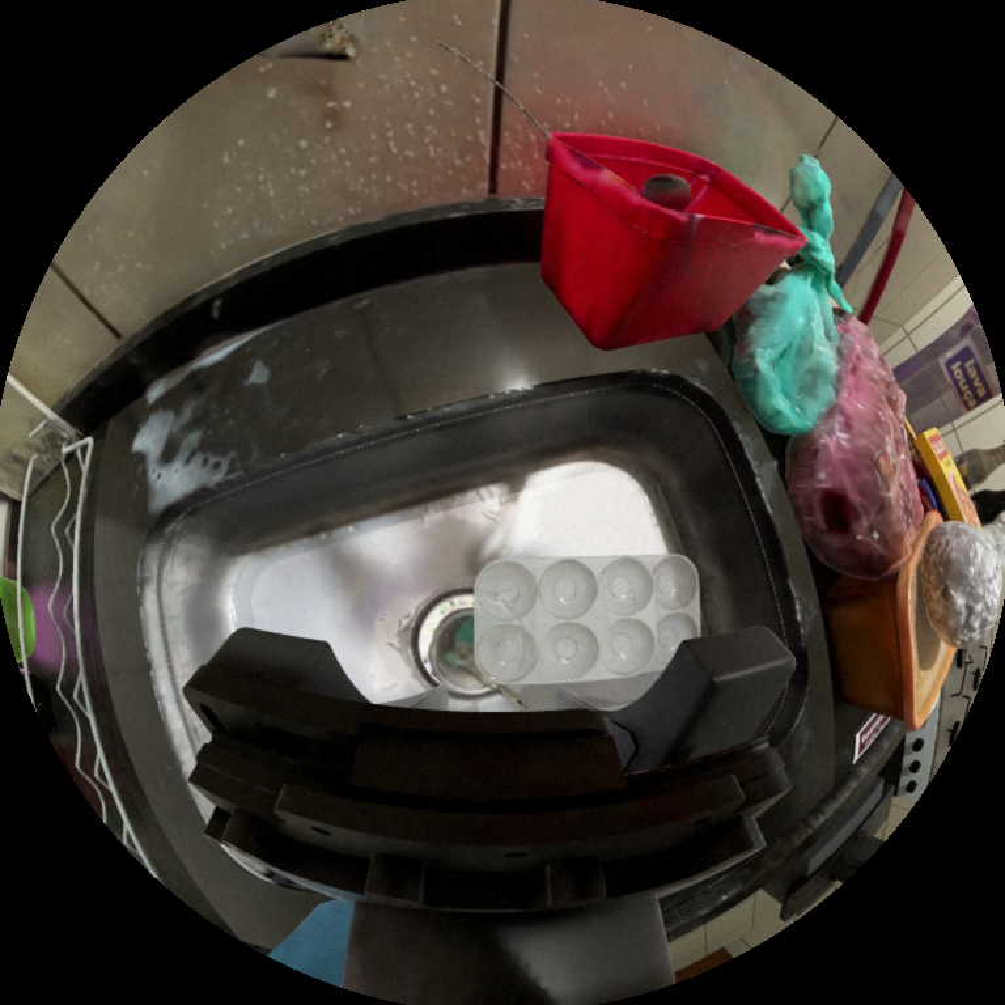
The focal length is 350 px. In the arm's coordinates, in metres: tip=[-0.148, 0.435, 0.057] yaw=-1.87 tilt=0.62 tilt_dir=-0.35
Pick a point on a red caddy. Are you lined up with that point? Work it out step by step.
Red caddy: pixel (673, 262)
Spot straight below the gripper: (490, 650)
Gap right in the image ≈ 0.085 m
Gap up in the image ≈ 0.200 m
Image right, in the arm's axes = (cos(yaw), sin(yaw)) = (cos(-1.87), sin(-1.87)) = (-0.295, -0.956)
Image up, in the arm's axes = (-sin(yaw), cos(yaw)) = (0.956, -0.295)
Move = gap right × image right + gap up × image up = 0.085 × (-0.295, -0.956) + 0.200 × (0.956, -0.295) = (0.166, -0.140) m
New position = tip + move = (-0.148, 0.435) + (0.166, -0.140) = (0.018, 0.295) m
Length of the move = √(0.166² + (-0.140)²) = 0.217 m
Lined up (within 0.02 m)? 0.217 ≥ 0.02, so no
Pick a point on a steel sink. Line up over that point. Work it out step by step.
Steel sink: pixel (634, 412)
Spot straight below the gripper: (490, 650)
Gap right in the image ≈ 0.123 m
Gap up in the image ≈ 0.198 m
Image right, in the arm's axes = (cos(yaw), sin(yaw)) = (cos(-1.87), sin(-1.87)) = (-0.295, -0.956)
Image up, in the arm's axes = (-sin(yaw), cos(yaw)) = (0.956, -0.295)
Move = gap right × image right + gap up × image up = 0.123 × (-0.295, -0.956) + 0.198 × (0.956, -0.295) = (0.153, -0.176) m
New position = tip + move = (-0.148, 0.435) + (0.153, -0.176) = (0.005, 0.259) m
Length of the move = √(0.153² + (-0.176)²) = 0.233 m
Lined up to begin with (within 0.02 m)? 0.233 ≥ 0.02, so no
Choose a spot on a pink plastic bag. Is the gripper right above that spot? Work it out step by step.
Pink plastic bag: pixel (865, 533)
Spot straight below the gripper: (490, 650)
Gap right in the image ≈ 0.221 m
Gap up in the image ≈ 0.062 m
Image right, in the arm's axes = (cos(yaw), sin(yaw)) = (cos(-1.87), sin(-1.87)) = (-0.295, -0.956)
Image up, in the arm's axes = (-sin(yaw), cos(yaw)) = (0.956, -0.295)
Move = gap right × image right + gap up × image up = 0.221 × (-0.295, -0.956) + 0.062 × (0.956, -0.295) = (-0.006, -0.230) m
New position = tip + move = (-0.148, 0.435) + (-0.006, -0.230) = (-0.154, 0.205) m
Length of the move = √((-0.006)² + (-0.230)²) = 0.230 m
Lined up (within 0.02 m)? 0.230 ≥ 0.02, so no
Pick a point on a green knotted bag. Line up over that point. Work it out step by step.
Green knotted bag: pixel (771, 323)
Spot straight below the gripper: (490, 650)
Gap right in the image ≈ 0.200 m
Gap up in the image ≈ 0.222 m
Image right, in the arm's axes = (cos(yaw), sin(yaw)) = (cos(-1.87), sin(-1.87)) = (-0.295, -0.956)
Image up, in the arm's axes = (-sin(yaw), cos(yaw)) = (0.956, -0.295)
Move = gap right × image right + gap up × image up = 0.200 × (-0.295, -0.956) + 0.222 × (0.956, -0.295) = (0.153, -0.257) m
New position = tip + move = (-0.148, 0.435) + (0.153, -0.257) = (0.005, 0.178) m
Length of the move = √(0.153² + (-0.257)²) = 0.299 m
Lined up to begin with (within 0.02 m)? 0.299 ≥ 0.02, so no
